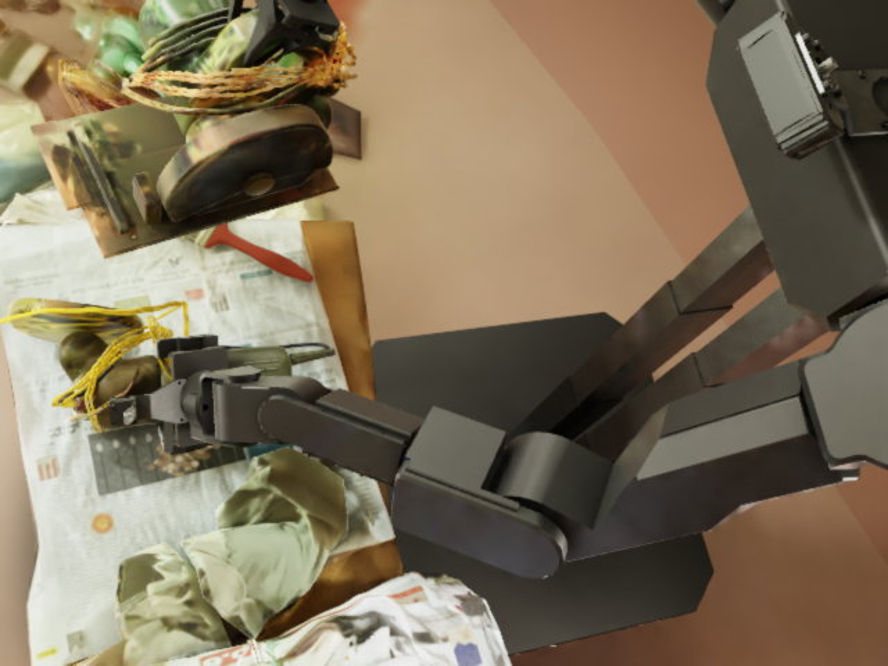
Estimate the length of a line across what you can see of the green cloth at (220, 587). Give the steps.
Real size: about 13.2 cm
Edges: (183, 539), (257, 634)
Size in pixels = sqrt((257 - 183)^2 + (634 - 539)^2) = 120 px
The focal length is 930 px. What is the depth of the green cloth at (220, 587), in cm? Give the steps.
Depth = focal length * real size / size in pixels = 930 * 13.2 / 120 = 102.3 cm
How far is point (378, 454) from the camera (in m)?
0.878
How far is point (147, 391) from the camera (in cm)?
103.5
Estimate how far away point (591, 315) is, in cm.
190.0
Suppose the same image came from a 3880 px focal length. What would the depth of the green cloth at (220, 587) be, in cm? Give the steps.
Depth = focal length * real size / size in pixels = 3880 * 13.2 / 120 = 426.8 cm
